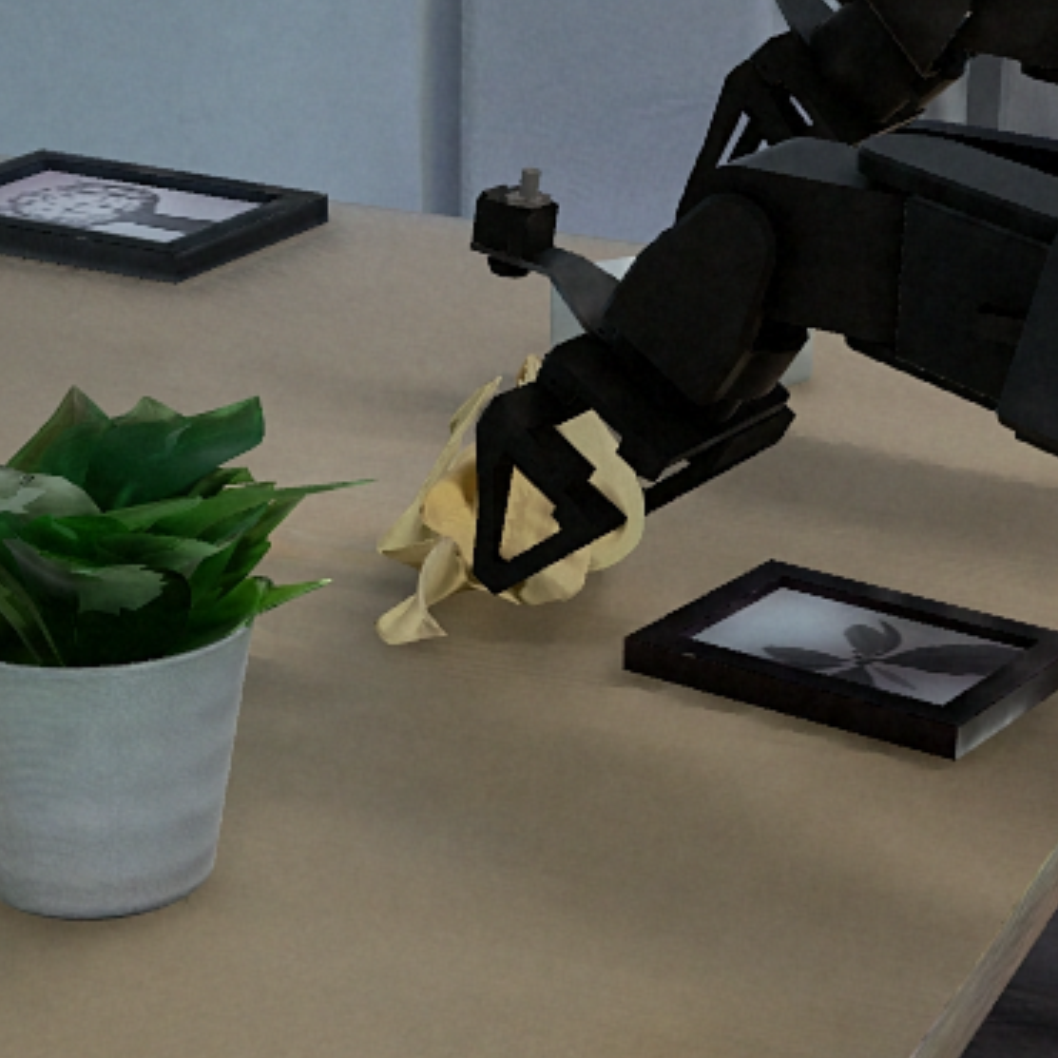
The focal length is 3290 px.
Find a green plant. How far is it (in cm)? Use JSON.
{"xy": [118, 557], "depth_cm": 105.0}
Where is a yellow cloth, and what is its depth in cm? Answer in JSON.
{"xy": [406, 540], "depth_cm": 138.0}
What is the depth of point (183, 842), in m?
1.103
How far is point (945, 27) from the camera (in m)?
1.559
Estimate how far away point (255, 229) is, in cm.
188.4
